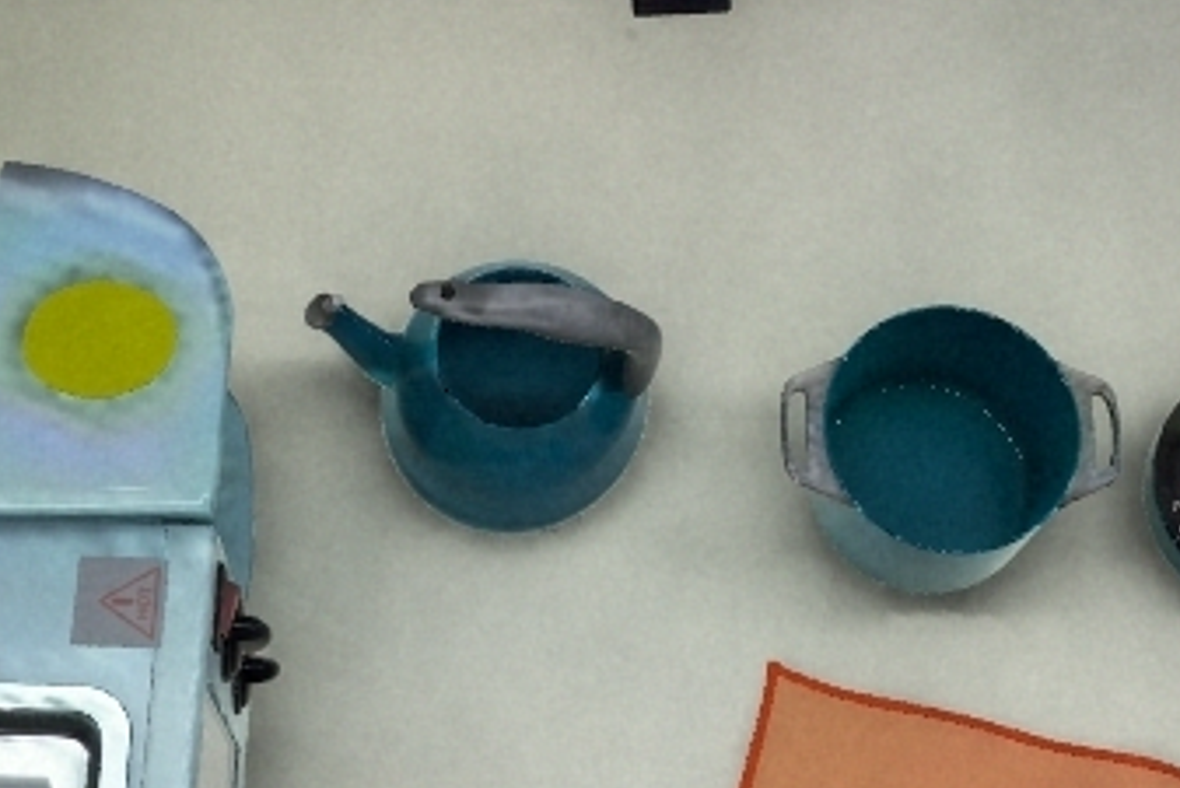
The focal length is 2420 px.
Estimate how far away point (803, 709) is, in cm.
108.3
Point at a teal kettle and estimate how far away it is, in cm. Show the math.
Location: (568, 386)
Edges: (382, 421), (657, 368)
Span in pixels = sqrt((657 - 382)^2 + (421 - 368)^2) = 280 px
Actual span: about 12.9 cm
Distance = focal length * actual span / span in pixels = 2420 * 12.9 / 280 = 111.5 cm
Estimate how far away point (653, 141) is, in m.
1.159
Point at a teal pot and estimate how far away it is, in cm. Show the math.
Location: (954, 495)
Edges: (819, 520), (1068, 368)
Span in pixels = sqrt((1068 - 819)^2 + (520 - 368)^2) = 292 px
Actual span: about 12.9 cm
Distance = focal length * actual span / span in pixels = 2420 * 12.9 / 292 = 106.9 cm
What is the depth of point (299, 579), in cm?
108.1
